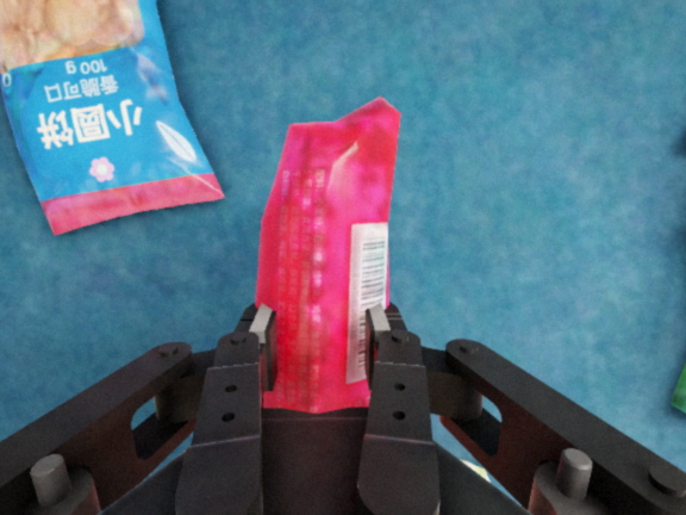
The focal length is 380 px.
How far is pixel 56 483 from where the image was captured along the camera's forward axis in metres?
0.067

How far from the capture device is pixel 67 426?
0.252 feet

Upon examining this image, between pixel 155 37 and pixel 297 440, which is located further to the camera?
pixel 155 37

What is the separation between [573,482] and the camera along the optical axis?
0.230ft

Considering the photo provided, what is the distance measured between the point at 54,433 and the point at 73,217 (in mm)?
206

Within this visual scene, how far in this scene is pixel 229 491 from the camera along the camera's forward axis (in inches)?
2.14

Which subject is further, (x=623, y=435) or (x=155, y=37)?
(x=155, y=37)

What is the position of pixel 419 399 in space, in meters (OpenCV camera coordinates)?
(0.016, 0.029, 0.078)

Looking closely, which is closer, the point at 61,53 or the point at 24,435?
the point at 24,435

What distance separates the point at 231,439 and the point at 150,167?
0.683 feet

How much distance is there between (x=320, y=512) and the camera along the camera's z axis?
61mm

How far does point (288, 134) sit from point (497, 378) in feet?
0.334

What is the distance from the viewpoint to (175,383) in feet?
0.332

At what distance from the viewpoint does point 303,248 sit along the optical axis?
0.413 ft

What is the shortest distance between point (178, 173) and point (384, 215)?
0.153 meters

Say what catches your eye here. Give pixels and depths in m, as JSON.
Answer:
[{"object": "blue biscuit bag", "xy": [63, 105], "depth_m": 0.221}]

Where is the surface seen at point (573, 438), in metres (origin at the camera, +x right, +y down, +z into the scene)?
(0.045, 0.035, 0.075)

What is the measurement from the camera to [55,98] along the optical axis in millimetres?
221
